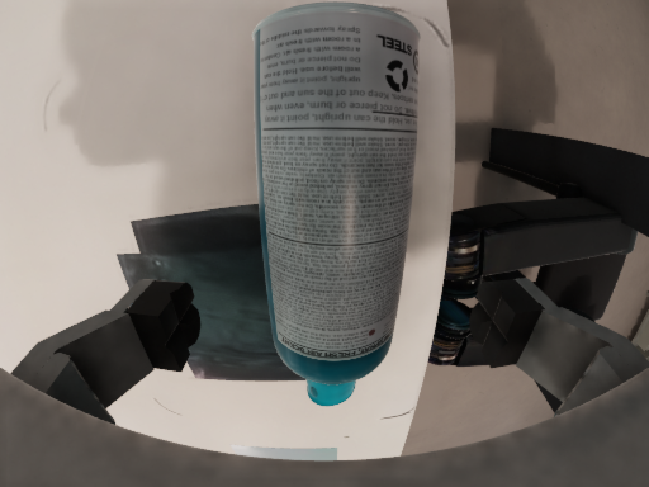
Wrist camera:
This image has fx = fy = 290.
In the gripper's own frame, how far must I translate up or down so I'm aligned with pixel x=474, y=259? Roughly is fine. 0.15 m down
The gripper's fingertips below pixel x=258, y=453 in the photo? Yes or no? No
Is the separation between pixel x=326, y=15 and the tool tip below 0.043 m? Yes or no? No
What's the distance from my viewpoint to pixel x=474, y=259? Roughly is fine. Approximately 0.42 m
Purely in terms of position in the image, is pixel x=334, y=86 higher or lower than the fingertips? Higher
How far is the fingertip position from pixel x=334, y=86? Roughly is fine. Approximately 0.06 m
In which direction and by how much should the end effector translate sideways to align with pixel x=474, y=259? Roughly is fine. 0.24 m to the right
